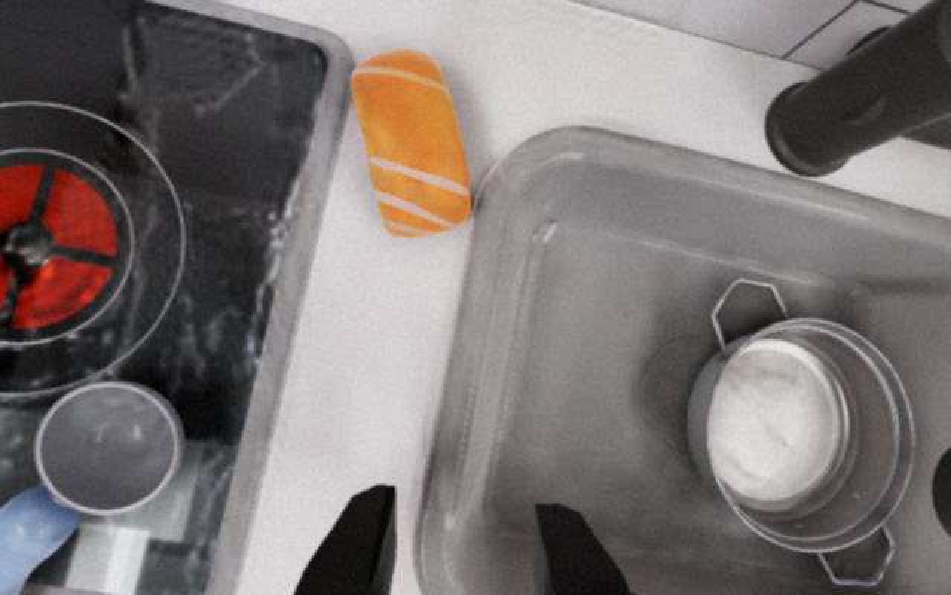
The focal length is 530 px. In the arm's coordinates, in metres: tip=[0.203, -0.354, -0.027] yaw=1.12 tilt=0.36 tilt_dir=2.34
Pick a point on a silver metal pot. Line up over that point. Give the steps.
Silver metal pot: at (826, 461)
Where the gripper would land: (458, 505)
Gap right in the picture ~ 0.190 m
Gap up in the picture ~ -0.004 m
Picture right, in the arm's axes = (cos(yaw), sin(yaw)) = (cos(1.12), sin(1.12)) = (0.436, 0.900)
Picture up, in the arm's axes = (-sin(yaw), cos(yaw)) = (-0.900, 0.436)
Move = gap right * picture right + gap up * picture up = 0.190 * (0.436, 0.900) + (-0.004) * (-0.900, 0.436) = (0.086, 0.169) m
Goal = tip + move = (0.203, -0.354) + (0.086, 0.169) = (0.289, -0.185) m
Length of the move = sqrt(0.086**2 + 0.169**2) = 0.190 m
Lined up before the move (within 0.02 m)? 0.190 >= 0.02, so no
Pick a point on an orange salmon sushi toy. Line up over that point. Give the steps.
Orange salmon sushi toy: at (412, 106)
Where the gripper would land: (458, 505)
Gap right in the picture ~ -0.016 m
Gap up in the picture ~ 0.123 m
Picture right, in the arm's axes = (cos(yaw), sin(yaw)) = (cos(1.12), sin(1.12)) = (0.436, 0.900)
Picture up, in the arm's axes = (-sin(yaw), cos(yaw)) = (-0.900, 0.436)
Move = gap right * picture right + gap up * picture up = -0.016 * (0.436, 0.900) + 0.123 * (-0.900, 0.436) = (-0.118, 0.039) m
Goal = tip + move = (0.203, -0.354) + (-0.118, 0.039) = (0.085, -0.315) m
Length of the move = sqrt((-0.118)**2 + 0.039**2) = 0.124 m
Lined up before the move (within 0.02 m)? 0.124 >= 0.02, so no
